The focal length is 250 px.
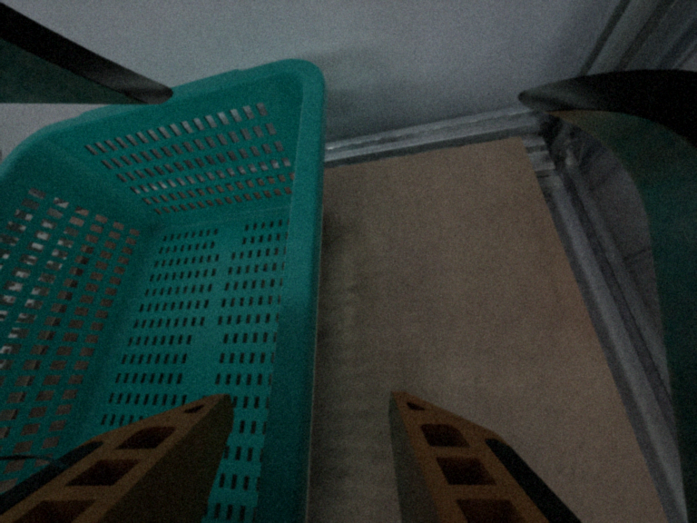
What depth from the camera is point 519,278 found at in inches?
6.94

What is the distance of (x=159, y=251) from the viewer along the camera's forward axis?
0.26 m

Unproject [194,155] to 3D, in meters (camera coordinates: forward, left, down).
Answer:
(0.207, 0.129, -0.088)

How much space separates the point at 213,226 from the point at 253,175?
8.0 centimetres

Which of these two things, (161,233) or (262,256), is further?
(161,233)

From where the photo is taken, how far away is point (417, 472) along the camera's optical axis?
59mm

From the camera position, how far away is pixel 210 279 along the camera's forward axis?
0.764 ft

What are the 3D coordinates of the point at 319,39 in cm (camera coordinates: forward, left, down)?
(24.1, 2.8, -21.6)

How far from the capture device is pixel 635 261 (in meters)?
0.20

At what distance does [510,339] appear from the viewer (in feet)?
0.54

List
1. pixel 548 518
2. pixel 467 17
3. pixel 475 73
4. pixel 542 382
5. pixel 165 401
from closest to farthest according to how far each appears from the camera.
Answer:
pixel 548 518 < pixel 542 382 < pixel 165 401 < pixel 467 17 < pixel 475 73

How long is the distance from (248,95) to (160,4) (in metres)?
0.16

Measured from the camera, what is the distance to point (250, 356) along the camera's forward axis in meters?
0.20

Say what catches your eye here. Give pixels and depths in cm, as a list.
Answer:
- green basket [53,156]: 20.7 cm

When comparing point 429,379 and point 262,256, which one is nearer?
point 429,379

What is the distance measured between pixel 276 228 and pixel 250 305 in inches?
2.99

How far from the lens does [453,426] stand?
0.235ft

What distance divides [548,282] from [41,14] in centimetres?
48.9
